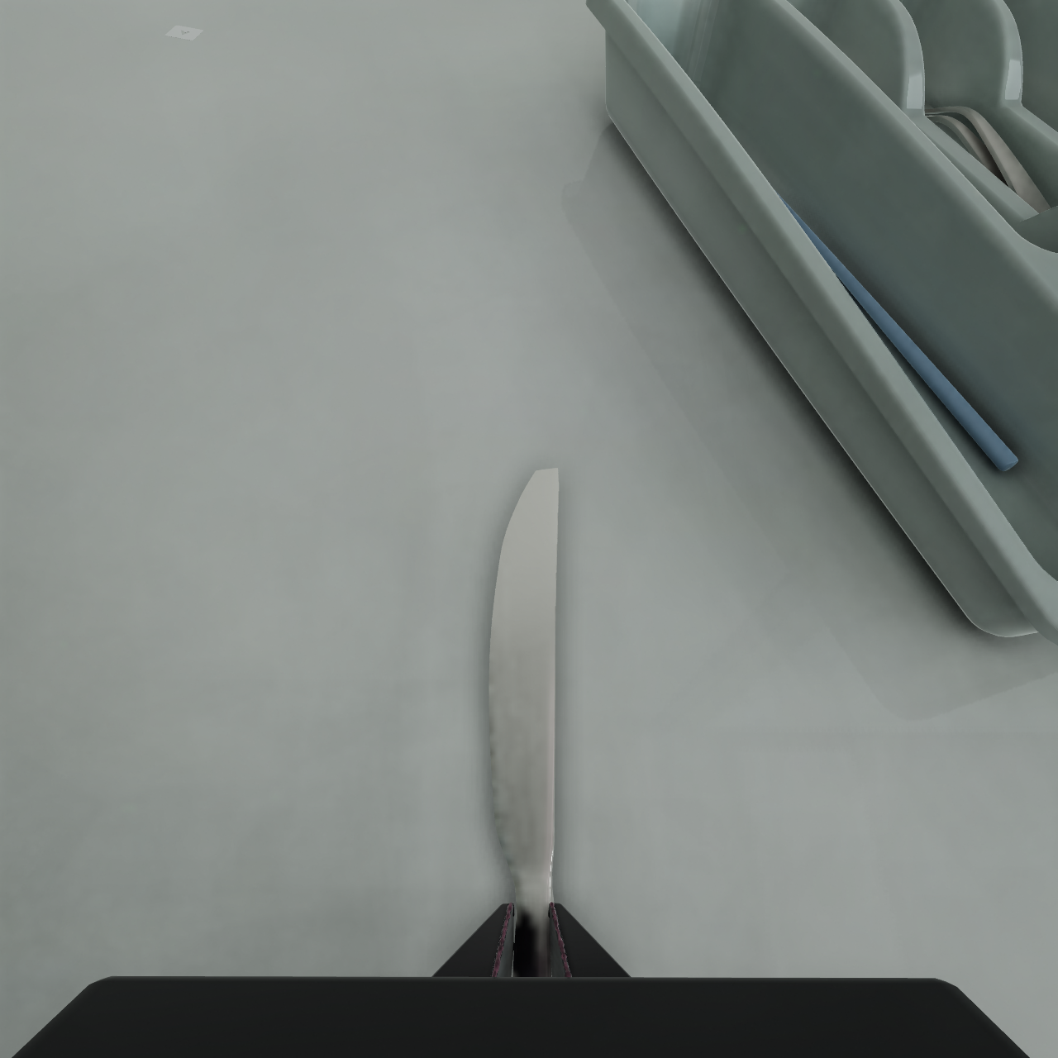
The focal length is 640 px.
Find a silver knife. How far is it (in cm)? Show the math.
Location: (529, 666)
Endpoints: (489, 721), (555, 722)
Size in the image = √((555 - 489)² + (722 - 721)²) = 66 px
Real size ≈ 1.7 cm
Depth = focal length · real size / size in the image = 640 · 1.7 / 66 = 16.5 cm
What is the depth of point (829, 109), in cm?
29.0
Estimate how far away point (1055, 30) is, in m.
0.365
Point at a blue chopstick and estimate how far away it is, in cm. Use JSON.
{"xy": [1002, 457], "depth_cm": 23.3}
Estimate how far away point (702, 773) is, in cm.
17.9
